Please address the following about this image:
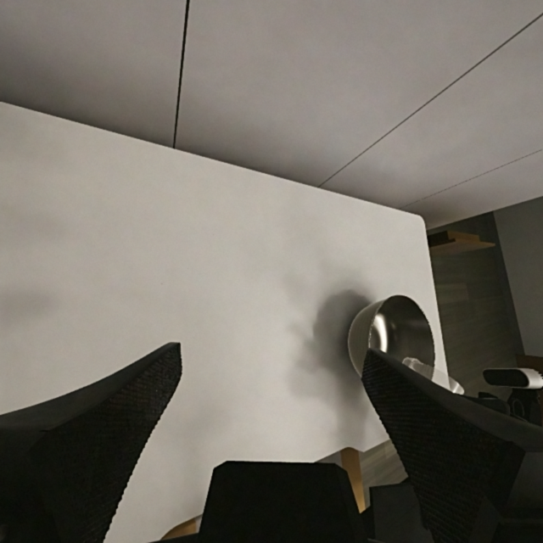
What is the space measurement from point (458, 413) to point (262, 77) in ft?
1.451

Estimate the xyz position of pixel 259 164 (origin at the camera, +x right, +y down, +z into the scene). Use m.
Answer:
(-0.031, -0.268, 0.540)

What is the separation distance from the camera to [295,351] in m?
0.431

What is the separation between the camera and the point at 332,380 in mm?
461

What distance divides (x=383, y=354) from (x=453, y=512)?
53 millimetres

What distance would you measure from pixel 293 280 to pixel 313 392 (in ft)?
0.749

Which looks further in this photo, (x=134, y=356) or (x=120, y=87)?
(x=120, y=87)

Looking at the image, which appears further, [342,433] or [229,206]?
[342,433]

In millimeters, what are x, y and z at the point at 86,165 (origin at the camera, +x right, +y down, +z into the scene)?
(-272, -156, 318)

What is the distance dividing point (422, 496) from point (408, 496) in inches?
24.12

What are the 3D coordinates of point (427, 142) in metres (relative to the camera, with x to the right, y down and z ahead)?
(0.350, -0.291, 0.487)

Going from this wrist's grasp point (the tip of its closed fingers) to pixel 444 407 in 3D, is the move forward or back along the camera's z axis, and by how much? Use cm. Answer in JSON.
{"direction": "back", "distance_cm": 5.4}

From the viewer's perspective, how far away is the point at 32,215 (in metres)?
0.283

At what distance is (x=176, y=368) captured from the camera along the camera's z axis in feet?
0.371

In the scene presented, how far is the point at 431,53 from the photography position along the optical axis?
1.021 ft

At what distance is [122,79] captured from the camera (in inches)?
12.99

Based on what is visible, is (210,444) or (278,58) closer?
(278,58)

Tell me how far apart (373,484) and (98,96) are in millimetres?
2156

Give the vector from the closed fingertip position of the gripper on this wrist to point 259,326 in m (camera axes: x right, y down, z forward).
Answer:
(-0.024, 0.053, 0.282)

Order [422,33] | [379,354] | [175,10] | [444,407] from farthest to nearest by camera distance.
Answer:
[422,33]
[175,10]
[379,354]
[444,407]

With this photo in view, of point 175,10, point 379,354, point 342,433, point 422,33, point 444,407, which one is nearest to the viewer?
point 444,407

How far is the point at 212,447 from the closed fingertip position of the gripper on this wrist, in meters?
0.326

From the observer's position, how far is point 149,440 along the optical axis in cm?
30.3

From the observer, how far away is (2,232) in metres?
0.268

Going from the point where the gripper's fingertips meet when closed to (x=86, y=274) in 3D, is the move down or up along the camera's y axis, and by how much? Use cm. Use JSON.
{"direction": "up", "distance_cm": 4.4}

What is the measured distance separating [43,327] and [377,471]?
6.403 ft

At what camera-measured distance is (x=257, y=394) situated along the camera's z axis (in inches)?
15.07
